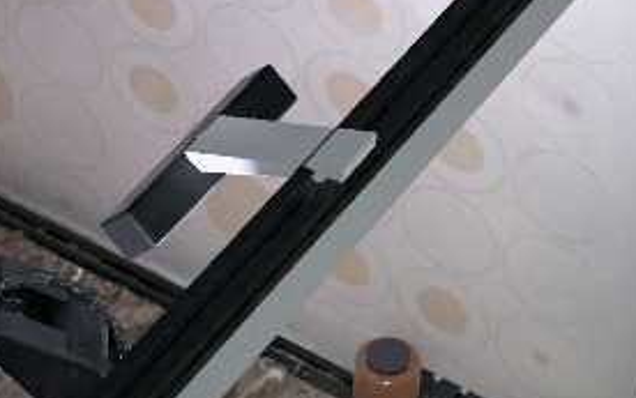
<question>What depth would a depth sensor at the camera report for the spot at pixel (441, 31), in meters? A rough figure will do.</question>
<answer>About 2.0 m.</answer>
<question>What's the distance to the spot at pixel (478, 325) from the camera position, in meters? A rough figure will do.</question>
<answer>About 3.0 m.</answer>
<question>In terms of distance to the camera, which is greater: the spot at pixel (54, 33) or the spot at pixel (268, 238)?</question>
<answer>The spot at pixel (54, 33).</answer>
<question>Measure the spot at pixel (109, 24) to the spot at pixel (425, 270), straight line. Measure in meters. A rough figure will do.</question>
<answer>About 0.4 m.</answer>
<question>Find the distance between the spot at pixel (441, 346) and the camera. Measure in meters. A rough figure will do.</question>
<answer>About 3.1 m.</answer>
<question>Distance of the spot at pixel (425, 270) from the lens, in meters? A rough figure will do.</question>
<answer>About 3.0 m.</answer>
